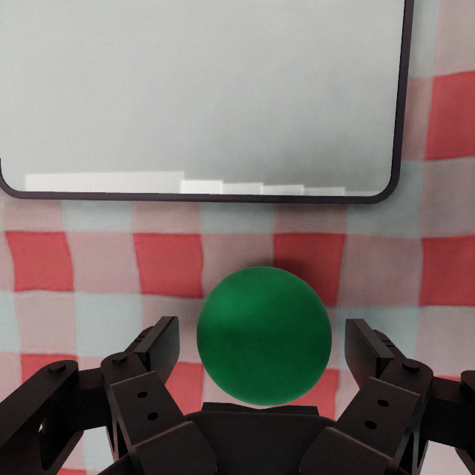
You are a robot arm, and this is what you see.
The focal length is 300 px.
* **TCP delta to the surface at (346, 272):** 4.8 centimetres right, 2.5 centimetres up and 2.8 centimetres forward.
* **tool tip to the surface at (35, 2):** 21.0 centimetres.
* **the surface at (220, 147) alignment move from the tool axis:** 2.3 centimetres left and 9.3 centimetres up.
